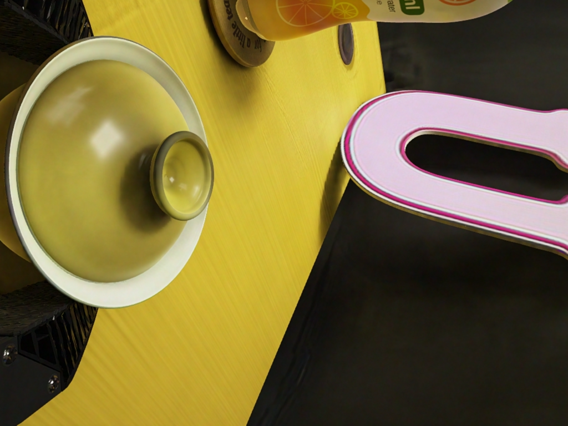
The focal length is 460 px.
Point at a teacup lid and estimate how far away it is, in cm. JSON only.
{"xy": [94, 167], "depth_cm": 13.8}
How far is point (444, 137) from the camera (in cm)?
64.2
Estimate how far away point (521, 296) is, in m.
0.450
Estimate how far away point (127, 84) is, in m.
0.152
